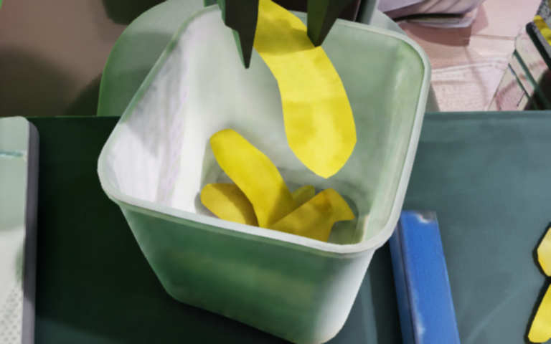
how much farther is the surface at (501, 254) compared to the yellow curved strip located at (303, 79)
5.9 inches
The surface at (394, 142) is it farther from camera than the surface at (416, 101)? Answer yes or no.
yes
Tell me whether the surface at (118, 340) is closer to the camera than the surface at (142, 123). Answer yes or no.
no
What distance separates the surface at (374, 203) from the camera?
15.5 inches
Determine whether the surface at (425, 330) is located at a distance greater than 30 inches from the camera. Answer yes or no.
no
